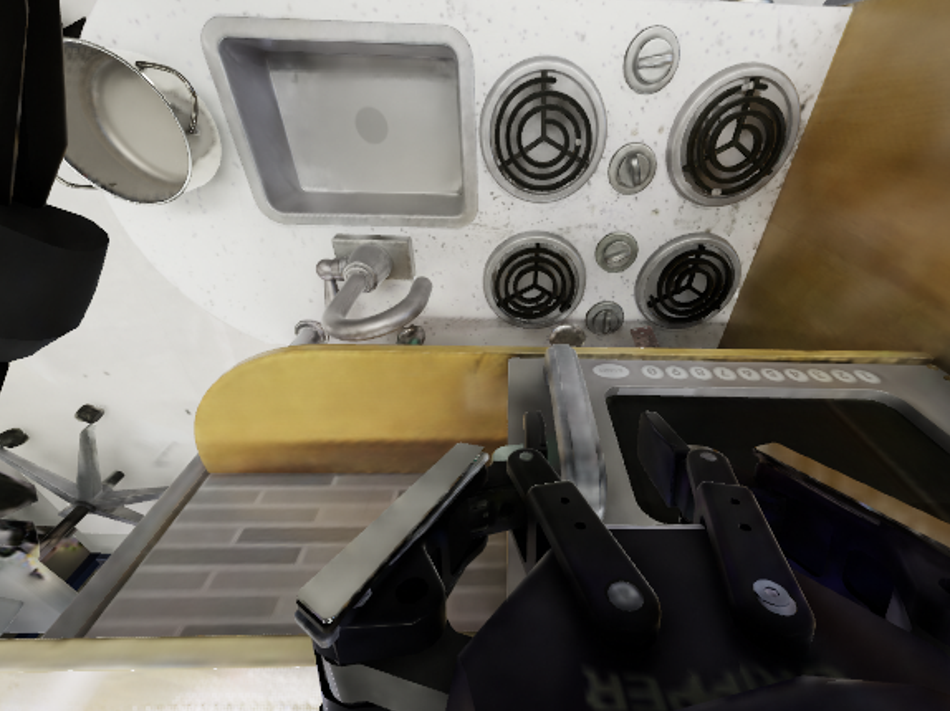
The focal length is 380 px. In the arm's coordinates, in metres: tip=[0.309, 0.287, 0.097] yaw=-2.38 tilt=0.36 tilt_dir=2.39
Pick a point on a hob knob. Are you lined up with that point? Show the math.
Hob knob: at (647, 63)
Going straight down, the gripper lands at: (582, 401)
Error right in the picture ≈ 0.096 m
Error up in the picture ≈ 0.143 m
Picture right, in the arm's axes = (cos(yaw), sin(yaw)) = (cos(-2.38), sin(-2.38)) = (-0.724, -0.690)
Picture up, in the arm's axes = (-sin(yaw), cos(yaw)) = (0.690, -0.724)
Move = error right · picture right + error up · picture up = 0.096 · (-0.724, -0.690) + 0.143 · (0.690, -0.724) = (0.029, -0.170) m
Target = tip + move = (0.309, 0.287) + (0.029, -0.170) = (0.338, 0.117) m
Distance to move = √(0.029² + (-0.170)²) = 0.172 m
Lined up (within 0.02 m)? 0.172 ≥ 0.02, so no
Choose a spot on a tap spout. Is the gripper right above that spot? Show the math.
Tap spout: at (419, 298)
Going straight down, the gripper lands at: (582, 401)
Error right in the picture ≈ -0.115 m
Error up in the picture ≈ -0.030 m (as if seen from straight overhead; perspective puts the point's pixel above the landing spot)
Picture right, in the arm's axes = (cos(yaw), sin(yaw)) = (cos(-2.38), sin(-2.38)) = (-0.724, -0.690)
Picture up, in the arm's axes = (-sin(yaw), cos(yaw)) = (0.690, -0.724)
Move = error right · picture right + error up · picture up = -0.115 · (-0.724, -0.690) + (-0.030) · (0.690, -0.724) = (0.063, 0.101) m
Target = tip + move = (0.309, 0.287) + (0.063, 0.101) = (0.372, 0.388) m
Distance to move = √(0.063² + 0.101²) = 0.119 m
Lined up (within 0.02 m)? 0.119 ≥ 0.02, so no
